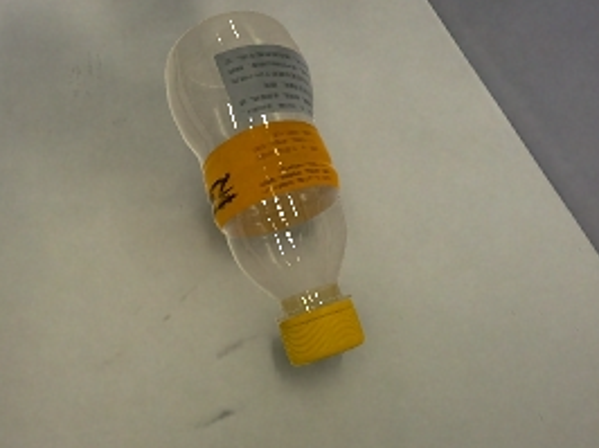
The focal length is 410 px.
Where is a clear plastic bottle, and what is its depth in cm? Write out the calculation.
Location: (255, 59)
Edge pixels: (215, 15), (316, 319)
Apparent span = sqrt((316 - 215)^2 + (319 - 15)^2) = 320 px
Real span: about 12.9 cm
Distance from the camera = focal length * real span / apparent span = 410 * 12.9 / 320 = 16.5 cm
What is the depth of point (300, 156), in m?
0.161
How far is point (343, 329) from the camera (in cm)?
15.0
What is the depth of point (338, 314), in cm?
15.2
